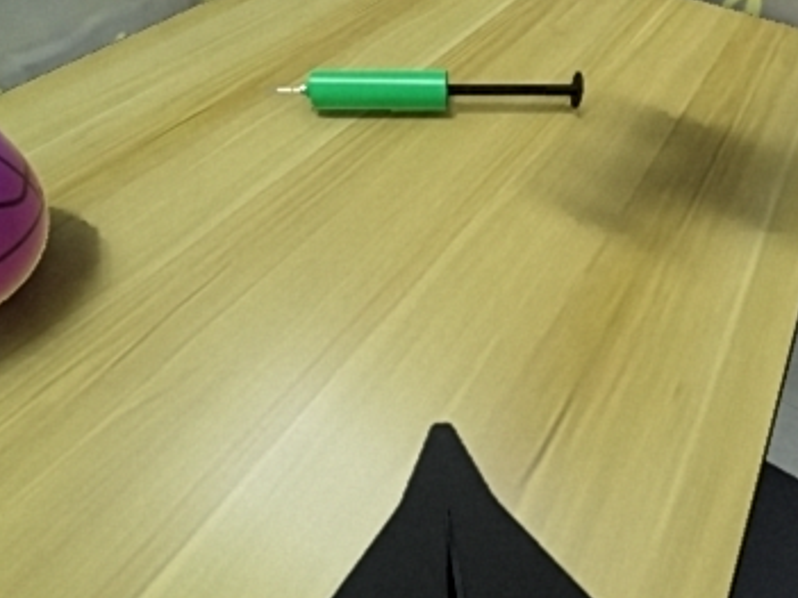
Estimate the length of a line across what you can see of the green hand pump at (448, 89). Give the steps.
Physical size ≈ 26.1 cm
Edge pixels: (264, 89), (583, 89)
Size in the image = 583 − 264 = 319 px
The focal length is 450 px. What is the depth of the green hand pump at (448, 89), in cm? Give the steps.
Depth = focal length × physical size ÷ size in the image = 450 × 26.1 ÷ 319 = 36.8 cm
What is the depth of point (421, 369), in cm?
24.5
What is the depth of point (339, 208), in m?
0.31
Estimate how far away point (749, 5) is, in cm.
49.8
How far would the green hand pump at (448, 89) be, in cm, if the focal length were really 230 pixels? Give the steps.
Depth = focal length × physical size ÷ size in the image = 230 × 26.1 ÷ 319 = 18.8 cm
